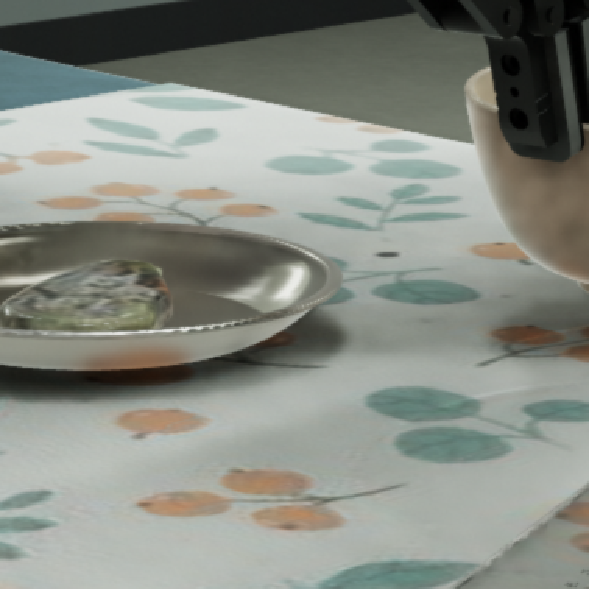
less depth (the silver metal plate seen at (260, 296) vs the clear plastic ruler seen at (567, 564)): clear plastic ruler
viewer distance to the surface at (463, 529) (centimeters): 83.8
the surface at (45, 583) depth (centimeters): 79.8
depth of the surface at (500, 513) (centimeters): 85.0
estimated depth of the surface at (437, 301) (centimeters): 105.6
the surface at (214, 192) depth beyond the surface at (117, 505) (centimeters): 35.1
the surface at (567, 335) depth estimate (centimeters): 101.7
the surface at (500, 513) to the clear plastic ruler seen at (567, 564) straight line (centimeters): 4.9
